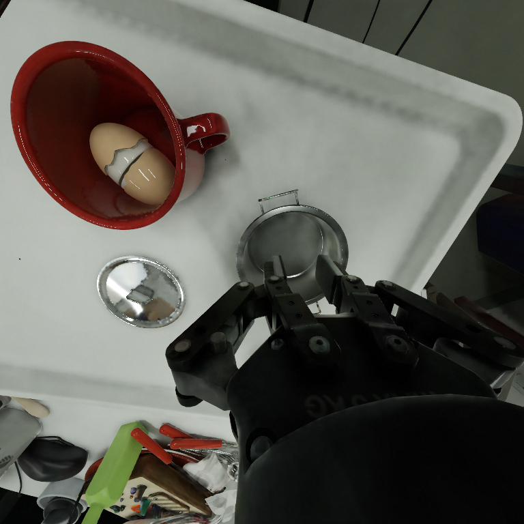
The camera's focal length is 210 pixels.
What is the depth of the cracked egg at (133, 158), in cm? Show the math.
Actual size ≈ 4.0 cm
Edge pixels: (114, 181), (148, 142)
Size in pixels = √((148 - 114)² + (181 - 142)²) = 52 px
Distance from the camera = focal length · actual size / size in pixels = 210 · 4.0 / 52 = 16.2 cm
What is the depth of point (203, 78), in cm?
17.0
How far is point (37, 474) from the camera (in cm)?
35.3
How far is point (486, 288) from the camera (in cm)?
113.3
